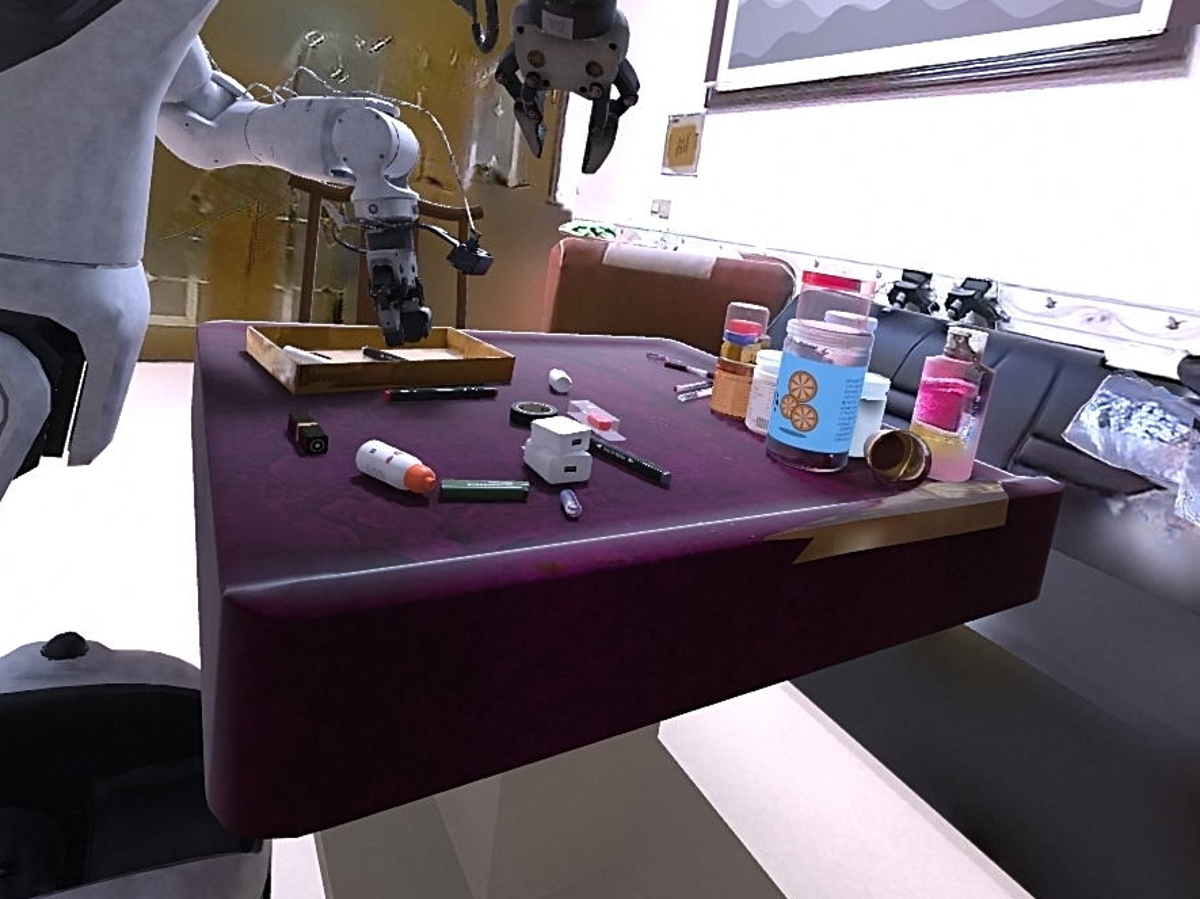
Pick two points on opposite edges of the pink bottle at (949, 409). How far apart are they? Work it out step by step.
Physical size ≈ 15.1 cm
Endpoints: (932, 478), (962, 362)
Size in the image = √((962 − 932)² + (478 − 362)²) = 120 px
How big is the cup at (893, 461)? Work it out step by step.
Physical size ≈ 7.5 cm
Endpoints: (866, 461), (931, 461)
Size in the image = 931 − 866 = 65 px
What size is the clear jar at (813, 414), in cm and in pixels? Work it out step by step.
Physical size ≈ 15.4 cm
Endpoints: (804, 468), (827, 343)
Size in the image = √((827 − 804)² + (468 − 343)²) = 127 px
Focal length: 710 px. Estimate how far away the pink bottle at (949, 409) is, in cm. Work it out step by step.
Depth = focal length × physical size / size in the image = 710 × 15.1 / 120 = 89.3 cm
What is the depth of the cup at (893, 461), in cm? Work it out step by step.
Depth = focal length × physical size / size in the image = 710 × 7.5 / 65 = 81.9 cm
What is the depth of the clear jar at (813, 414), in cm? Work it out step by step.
Depth = focal length × physical size / size in the image = 710 × 15.4 / 127 = 86.1 cm
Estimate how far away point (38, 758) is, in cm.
84.5
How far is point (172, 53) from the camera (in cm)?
60.7
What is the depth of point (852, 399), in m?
0.852
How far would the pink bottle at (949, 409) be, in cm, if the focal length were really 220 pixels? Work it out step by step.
Depth = focal length × physical size / size in the image = 220 × 15.1 / 120 = 27.7 cm
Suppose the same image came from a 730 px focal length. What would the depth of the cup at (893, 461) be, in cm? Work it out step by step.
Depth = focal length × physical size / size in the image = 730 × 7.5 / 65 = 84.2 cm
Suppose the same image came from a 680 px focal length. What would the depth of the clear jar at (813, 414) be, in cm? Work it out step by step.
Depth = focal length × physical size / size in the image = 680 × 15.4 / 127 = 82.5 cm
